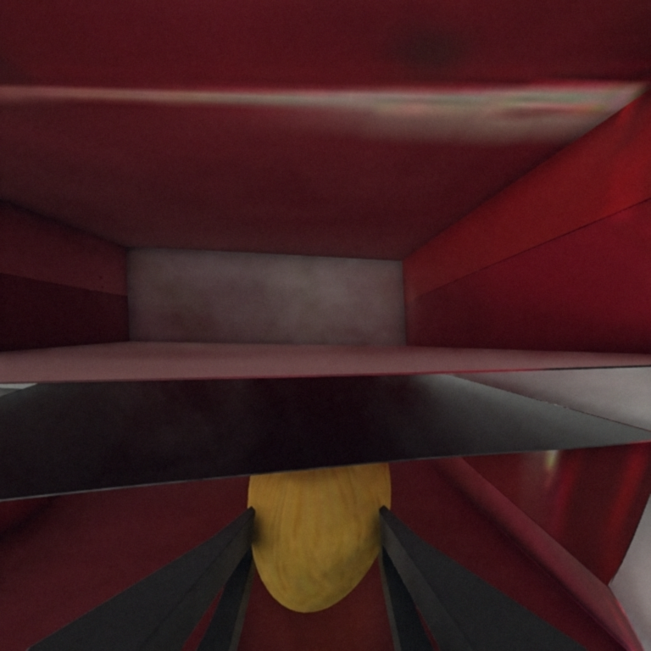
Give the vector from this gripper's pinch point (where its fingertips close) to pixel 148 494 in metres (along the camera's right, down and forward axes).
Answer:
(-0.116, 0.031, 0.060)

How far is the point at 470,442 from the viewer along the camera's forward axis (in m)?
0.082

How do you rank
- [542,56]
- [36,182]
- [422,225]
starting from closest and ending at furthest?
[542,56], [36,182], [422,225]

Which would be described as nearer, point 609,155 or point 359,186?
point 609,155

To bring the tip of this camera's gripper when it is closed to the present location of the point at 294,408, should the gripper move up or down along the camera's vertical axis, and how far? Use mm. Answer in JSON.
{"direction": "up", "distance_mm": 44}

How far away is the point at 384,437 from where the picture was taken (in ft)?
0.286

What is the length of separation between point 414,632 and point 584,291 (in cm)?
12.2

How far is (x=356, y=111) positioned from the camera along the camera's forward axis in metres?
0.085

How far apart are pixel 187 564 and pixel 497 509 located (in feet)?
0.519

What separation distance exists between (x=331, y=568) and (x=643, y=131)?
0.159m

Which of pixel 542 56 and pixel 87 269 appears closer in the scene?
pixel 542 56

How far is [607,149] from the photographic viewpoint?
8.2cm

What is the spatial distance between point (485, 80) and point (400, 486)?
0.230 metres

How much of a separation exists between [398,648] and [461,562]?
0.077 meters

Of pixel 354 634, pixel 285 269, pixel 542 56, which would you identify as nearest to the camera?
pixel 542 56

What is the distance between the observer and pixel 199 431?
0.319ft

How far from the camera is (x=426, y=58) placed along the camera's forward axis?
6.8 centimetres

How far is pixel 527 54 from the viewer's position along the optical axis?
0.067 metres

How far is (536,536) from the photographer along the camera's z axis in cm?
11.3

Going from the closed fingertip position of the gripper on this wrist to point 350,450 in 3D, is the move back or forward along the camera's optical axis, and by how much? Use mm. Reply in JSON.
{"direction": "back", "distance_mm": 30}

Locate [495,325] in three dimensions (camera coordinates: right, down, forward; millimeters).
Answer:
(92, 0, 137)

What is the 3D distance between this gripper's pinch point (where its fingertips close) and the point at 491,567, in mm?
98

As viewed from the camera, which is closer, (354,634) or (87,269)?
(354,634)

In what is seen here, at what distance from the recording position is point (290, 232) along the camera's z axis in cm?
19.1

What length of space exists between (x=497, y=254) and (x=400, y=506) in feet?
0.552

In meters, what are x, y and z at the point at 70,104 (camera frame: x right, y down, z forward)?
(-0.082, -0.071, 0.082)

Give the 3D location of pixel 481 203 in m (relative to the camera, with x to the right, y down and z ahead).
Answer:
(0.091, -0.071, 0.147)
